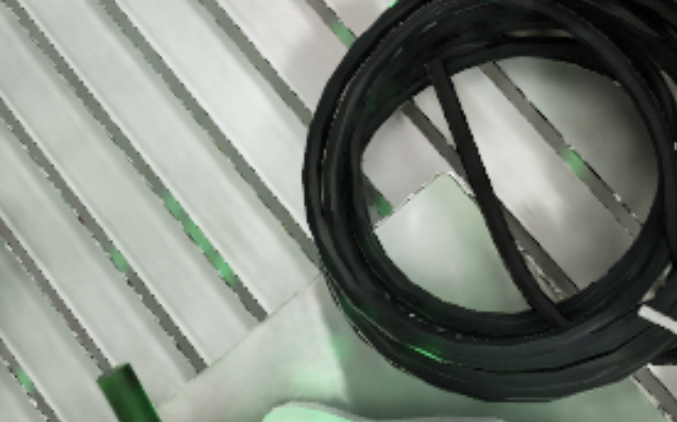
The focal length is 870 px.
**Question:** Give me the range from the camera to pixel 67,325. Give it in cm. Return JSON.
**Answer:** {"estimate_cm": 32.9}

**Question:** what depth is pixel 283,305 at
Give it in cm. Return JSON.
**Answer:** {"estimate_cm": 30.7}

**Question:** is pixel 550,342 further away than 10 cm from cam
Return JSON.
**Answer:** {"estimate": true}

